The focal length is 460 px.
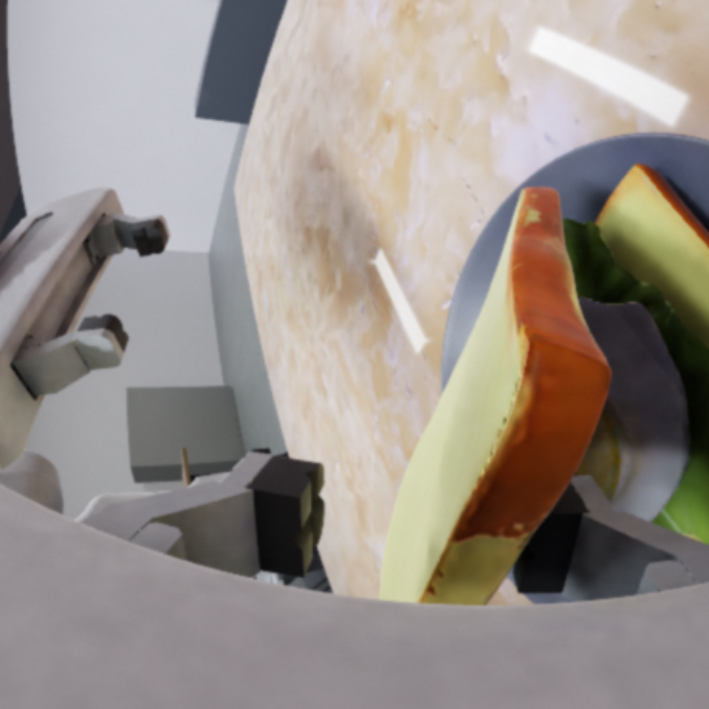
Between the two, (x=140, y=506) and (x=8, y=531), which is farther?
(x=140, y=506)

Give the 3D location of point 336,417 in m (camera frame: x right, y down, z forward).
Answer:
(-0.015, 0.052, 0.386)

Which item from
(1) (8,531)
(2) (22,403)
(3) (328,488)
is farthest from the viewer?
(3) (328,488)

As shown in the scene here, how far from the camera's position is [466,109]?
210 millimetres

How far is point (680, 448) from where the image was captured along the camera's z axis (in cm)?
9.2

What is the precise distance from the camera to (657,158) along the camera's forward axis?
0.347ft

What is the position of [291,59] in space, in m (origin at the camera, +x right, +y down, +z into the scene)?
(-0.092, -0.368, 0.500)

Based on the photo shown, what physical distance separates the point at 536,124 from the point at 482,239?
58 mm

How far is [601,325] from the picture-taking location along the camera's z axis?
11.2 cm

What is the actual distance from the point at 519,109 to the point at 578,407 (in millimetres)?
182

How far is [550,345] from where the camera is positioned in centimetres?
4.4

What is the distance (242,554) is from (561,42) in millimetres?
209

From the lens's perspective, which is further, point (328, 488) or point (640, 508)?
point (328, 488)

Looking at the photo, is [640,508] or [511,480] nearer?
[511,480]

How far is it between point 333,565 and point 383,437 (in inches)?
7.65

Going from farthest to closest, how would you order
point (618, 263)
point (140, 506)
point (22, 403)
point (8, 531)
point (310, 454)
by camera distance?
point (310, 454) → point (22, 403) → point (618, 263) → point (140, 506) → point (8, 531)

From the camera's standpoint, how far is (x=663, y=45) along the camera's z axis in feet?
0.351

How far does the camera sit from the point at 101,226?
0.794 feet

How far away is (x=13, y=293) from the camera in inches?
7.26

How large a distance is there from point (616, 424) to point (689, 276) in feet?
0.143

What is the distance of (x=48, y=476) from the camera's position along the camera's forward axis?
0.521 m

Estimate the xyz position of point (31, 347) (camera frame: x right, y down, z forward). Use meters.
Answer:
(-0.139, 0.004, 0.167)

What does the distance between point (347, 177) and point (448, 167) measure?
136mm
